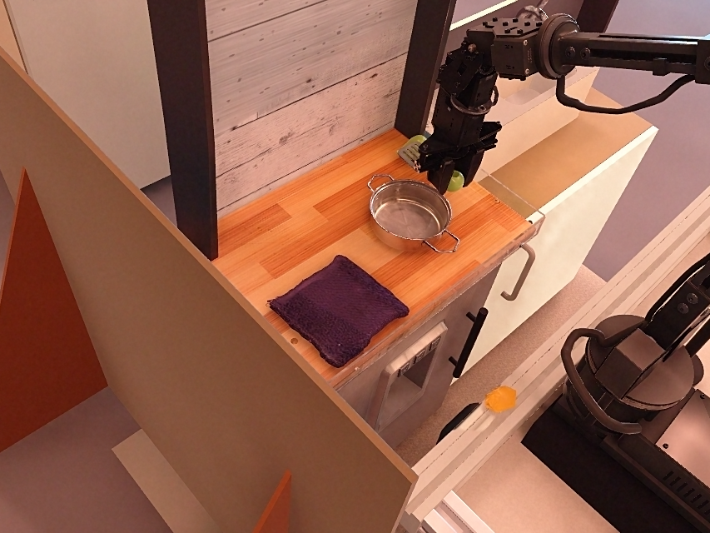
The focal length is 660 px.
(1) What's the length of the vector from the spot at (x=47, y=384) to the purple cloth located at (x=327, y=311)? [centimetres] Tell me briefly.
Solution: Around 61.1 centimetres.
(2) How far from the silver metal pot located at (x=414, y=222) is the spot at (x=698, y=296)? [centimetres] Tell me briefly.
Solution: Roughly 35.8 centimetres.
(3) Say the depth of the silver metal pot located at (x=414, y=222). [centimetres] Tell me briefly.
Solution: Close to 79.5 centimetres.
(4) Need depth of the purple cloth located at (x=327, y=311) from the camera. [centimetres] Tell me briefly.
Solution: Looks like 68.6 centimetres.
